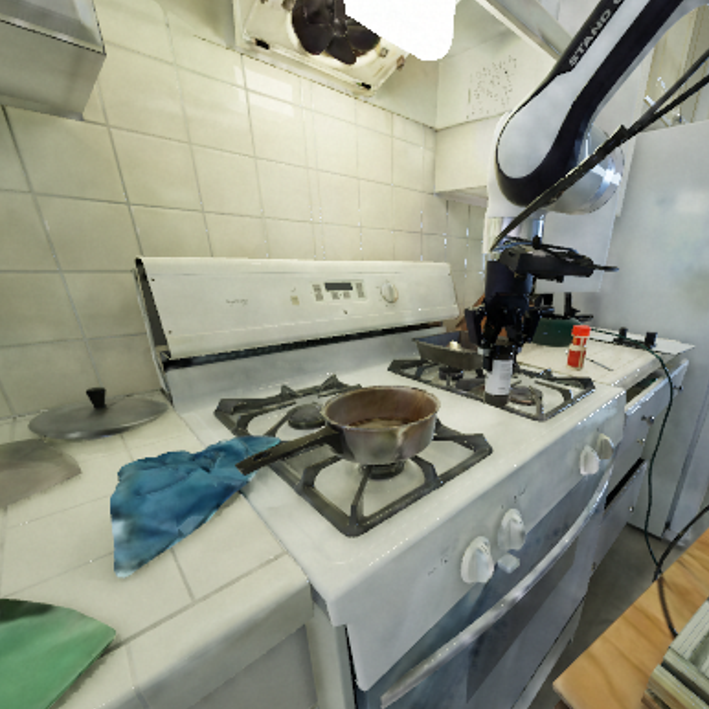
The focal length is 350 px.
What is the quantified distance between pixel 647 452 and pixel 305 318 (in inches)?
59.28

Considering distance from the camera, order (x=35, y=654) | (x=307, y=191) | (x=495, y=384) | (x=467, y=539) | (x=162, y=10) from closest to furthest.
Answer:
(x=35, y=654)
(x=467, y=539)
(x=495, y=384)
(x=162, y=10)
(x=307, y=191)

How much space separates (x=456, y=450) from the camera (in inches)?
20.65

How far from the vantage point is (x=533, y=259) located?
1.341 ft

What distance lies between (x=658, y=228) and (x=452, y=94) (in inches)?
35.53

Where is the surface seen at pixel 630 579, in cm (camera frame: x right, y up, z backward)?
(112.2, -91.0, -103.6)

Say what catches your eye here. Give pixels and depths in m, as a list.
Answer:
- blue cloth (179,480): 0.431 m

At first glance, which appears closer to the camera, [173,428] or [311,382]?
[173,428]

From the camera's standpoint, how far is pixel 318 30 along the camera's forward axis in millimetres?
772

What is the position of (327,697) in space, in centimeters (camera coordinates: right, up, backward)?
(-1.9, -38.1, -36.1)

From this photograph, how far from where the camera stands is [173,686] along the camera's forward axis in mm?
264

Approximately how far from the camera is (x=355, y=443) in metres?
0.434

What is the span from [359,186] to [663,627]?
40.87 inches

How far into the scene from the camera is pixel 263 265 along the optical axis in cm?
79.7

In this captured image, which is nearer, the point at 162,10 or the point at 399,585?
the point at 399,585

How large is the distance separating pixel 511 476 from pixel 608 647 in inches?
8.31

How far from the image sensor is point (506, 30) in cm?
82.5

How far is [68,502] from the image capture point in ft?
1.580
